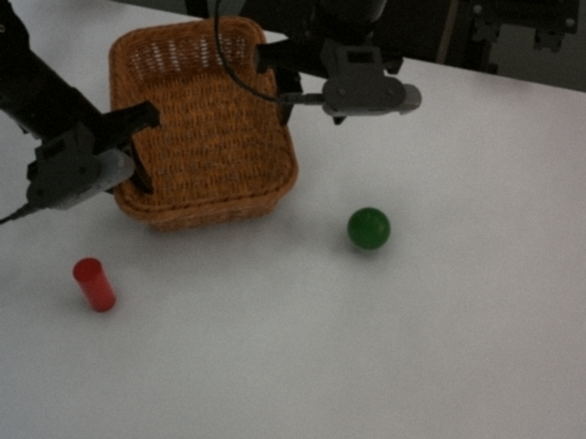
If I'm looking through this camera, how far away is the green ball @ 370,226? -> 26.7 inches.
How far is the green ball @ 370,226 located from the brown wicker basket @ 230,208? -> The distance is about 5.5 inches.
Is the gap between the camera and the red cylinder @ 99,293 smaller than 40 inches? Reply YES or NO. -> YES
